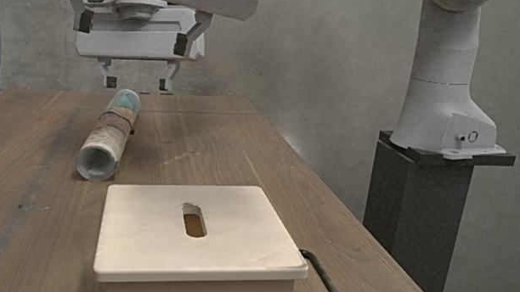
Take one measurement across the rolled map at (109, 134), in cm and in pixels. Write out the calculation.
True span ~ 6.4 cm
Opposite edges: (95, 126), (124, 144)
Apparent span = sqrt((124 - 95)**2 + (144 - 126)**2) = 34 px
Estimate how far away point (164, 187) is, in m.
0.449
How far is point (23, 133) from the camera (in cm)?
96.5
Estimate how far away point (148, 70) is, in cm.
142.0
